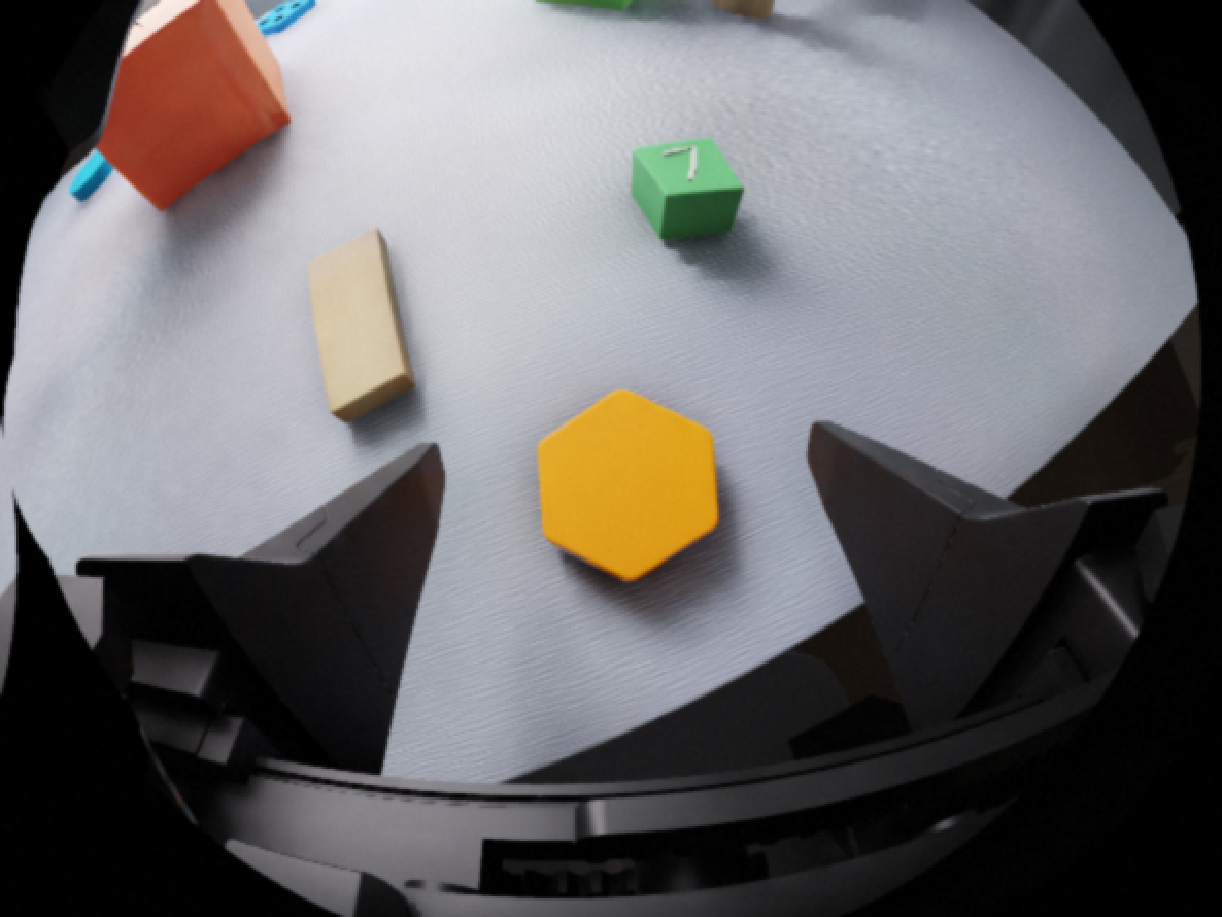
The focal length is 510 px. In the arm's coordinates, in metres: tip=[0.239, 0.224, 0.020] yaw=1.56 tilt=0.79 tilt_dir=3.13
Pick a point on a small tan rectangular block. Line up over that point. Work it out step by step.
Small tan rectangular block: pixel (361, 275)
Spot straight below the gripper: (626, 470)
Gap right in the picture: about -0.085 m
Gap up in the picture: about 0.077 m
Picture right, in the arm's axes = (cos(yaw), sin(yaw)) = (cos(1.56), sin(1.56)) = (0.011, 1.000)
Picture up, in the arm's axes = (-sin(yaw), cos(yaw)) = (-1.000, 0.011)
Move = gap right * picture right + gap up * picture up = -0.085 * (0.011, 1.000) + 0.077 * (-1.000, 0.011) = (-0.078, -0.084) m
New position = tip + move = (0.239, 0.224) + (-0.078, -0.084) = (0.161, 0.140) m
Length of the move = sqrt((-0.078)^2 + (-0.084)^2) = 0.115 m
Lined up before the move (within 0.02 m)? 0.115 >= 0.02, so no
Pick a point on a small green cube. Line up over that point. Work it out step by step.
Small green cube: pixel (676, 190)
Spot straight below the gripper: (626, 470)
Gap right in the picture: about 0.024 m
Gap up in the picture: about 0.088 m
Picture right, in the arm's axes = (cos(yaw), sin(yaw)) = (cos(1.56), sin(1.56)) = (0.011, 1.000)
Picture up, in the arm's axes = (-sin(yaw), cos(yaw)) = (-1.000, 0.011)
Move = gap right * picture right + gap up * picture up = 0.024 * (0.011, 1.000) + 0.088 * (-1.000, 0.011) = (-0.088, 0.025) m
New position = tip + move = (0.239, 0.224) + (-0.088, 0.025) = (0.151, 0.249) m
Length of the move = sqrt((-0.088)^2 + 0.025^2) = 0.091 m
Lined up before the move (within 0.02 m)? 0.091 >= 0.02, so no
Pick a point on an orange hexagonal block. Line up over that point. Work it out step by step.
Orange hexagonal block: pixel (633, 474)
Spot straight below the gripper: (626, 470)
Gap right in the picture: about 0.002 m
Gap up in the picture: about -0.002 m
Picture right, in the arm's axes = (cos(yaw), sin(yaw)) = (cos(1.56), sin(1.56)) = (0.011, 1.000)
Picture up, in the arm's axes = (-sin(yaw), cos(yaw)) = (-1.000, 0.011)
Move = gap right * picture right + gap up * picture up = 0.002 * (0.011, 1.000) + (-0.002) * (-1.000, 0.011) = (0.002, 0.002) m
New position = tip + move = (0.239, 0.224) + (0.002, 0.002) = (0.241, 0.226) m
Length of the move = sqrt(0.002^2 + 0.002^2) = 0.003 m
Lined up before the move (within 0.02 m)? 0.003 < 0.02, so yes
